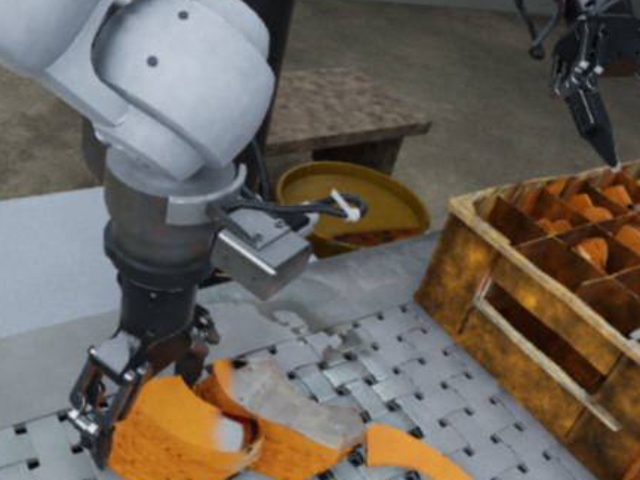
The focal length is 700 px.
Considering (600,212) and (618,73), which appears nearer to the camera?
(618,73)

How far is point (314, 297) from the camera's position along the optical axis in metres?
0.74

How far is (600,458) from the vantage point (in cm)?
62.3

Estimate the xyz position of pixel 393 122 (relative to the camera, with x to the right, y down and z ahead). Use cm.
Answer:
(15.2, -24.6, 148.9)

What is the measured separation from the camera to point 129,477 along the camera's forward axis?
50.9 cm

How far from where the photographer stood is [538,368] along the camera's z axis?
2.147 ft

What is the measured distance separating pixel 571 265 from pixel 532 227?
5.4 cm

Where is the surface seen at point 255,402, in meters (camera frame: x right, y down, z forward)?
(-0.051, 0.127, 0.545)

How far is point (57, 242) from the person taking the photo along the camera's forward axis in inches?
34.82

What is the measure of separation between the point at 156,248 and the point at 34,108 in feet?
4.72

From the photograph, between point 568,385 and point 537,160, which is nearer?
point 568,385

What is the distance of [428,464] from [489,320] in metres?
0.17

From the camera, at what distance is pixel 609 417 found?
605mm

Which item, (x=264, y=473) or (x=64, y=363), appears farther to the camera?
(x=64, y=363)

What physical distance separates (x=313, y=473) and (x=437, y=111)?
5.828 ft

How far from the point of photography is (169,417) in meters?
0.51

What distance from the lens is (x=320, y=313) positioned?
2.353 ft

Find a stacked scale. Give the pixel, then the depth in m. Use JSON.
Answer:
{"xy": [280, 400], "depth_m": 0.553}
